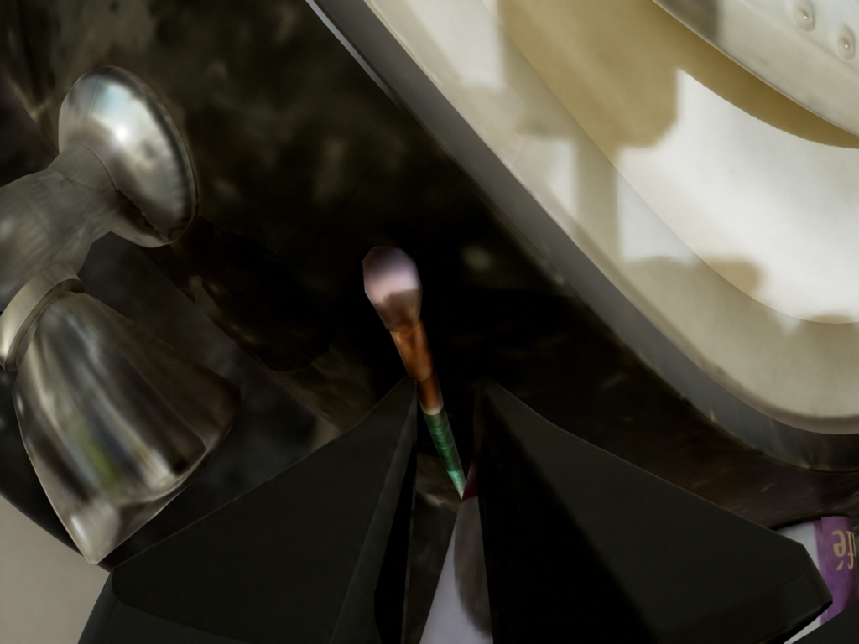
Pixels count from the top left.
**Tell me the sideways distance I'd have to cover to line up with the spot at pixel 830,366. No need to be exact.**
17 cm right

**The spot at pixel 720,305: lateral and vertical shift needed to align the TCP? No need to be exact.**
10 cm right, then 1 cm up

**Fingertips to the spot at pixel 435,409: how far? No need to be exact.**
1 cm

